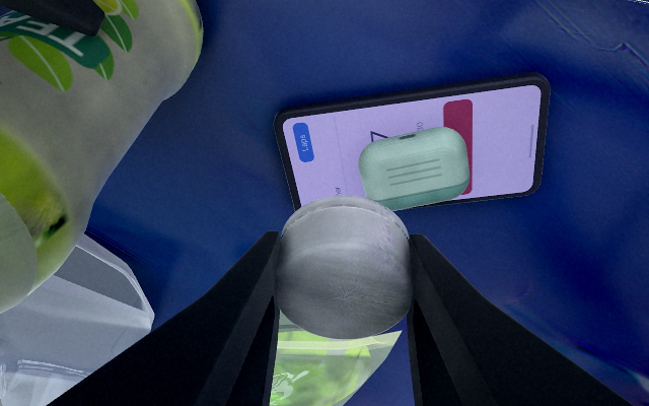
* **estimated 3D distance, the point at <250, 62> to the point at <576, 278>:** 270 millimeters
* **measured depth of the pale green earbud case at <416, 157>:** 278 millimeters
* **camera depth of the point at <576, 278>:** 368 millimeters
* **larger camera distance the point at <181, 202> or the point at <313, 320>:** The point at <181, 202>
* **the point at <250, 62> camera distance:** 278 millimeters
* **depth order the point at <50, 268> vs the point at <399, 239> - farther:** The point at <50, 268>
